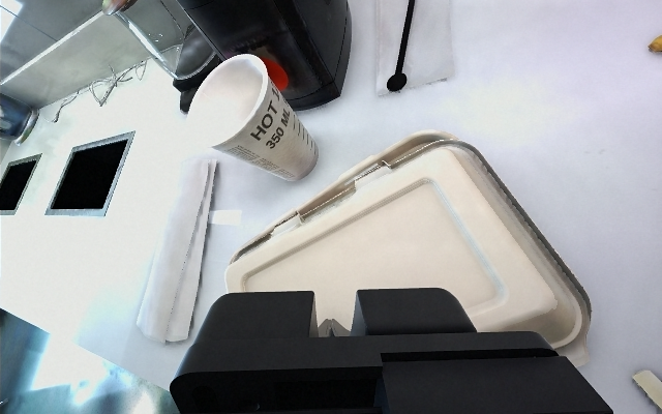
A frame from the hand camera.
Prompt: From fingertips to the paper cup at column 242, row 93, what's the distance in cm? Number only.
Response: 23.2

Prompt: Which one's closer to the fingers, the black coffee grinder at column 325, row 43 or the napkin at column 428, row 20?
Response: black coffee grinder

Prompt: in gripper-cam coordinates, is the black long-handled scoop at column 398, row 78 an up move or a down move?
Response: up

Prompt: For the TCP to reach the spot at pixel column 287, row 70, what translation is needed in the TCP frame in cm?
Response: 3.8 to the left; 13.8 up; 19.2 forward

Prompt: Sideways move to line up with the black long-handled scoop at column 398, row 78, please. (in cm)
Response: 8.0 to the right

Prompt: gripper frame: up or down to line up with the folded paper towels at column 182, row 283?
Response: down

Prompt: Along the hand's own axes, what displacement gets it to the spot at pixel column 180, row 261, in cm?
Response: 18.8 to the left; 8.0 down; 16.8 forward

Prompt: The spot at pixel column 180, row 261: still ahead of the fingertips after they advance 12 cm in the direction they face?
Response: yes

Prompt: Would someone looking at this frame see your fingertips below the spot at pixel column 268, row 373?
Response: no

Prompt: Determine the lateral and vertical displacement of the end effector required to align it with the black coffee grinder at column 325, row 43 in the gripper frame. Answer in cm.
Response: 0.1 to the right; 16.3 up

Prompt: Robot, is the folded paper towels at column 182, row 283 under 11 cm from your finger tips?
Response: no

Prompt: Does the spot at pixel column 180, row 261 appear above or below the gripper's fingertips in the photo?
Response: above

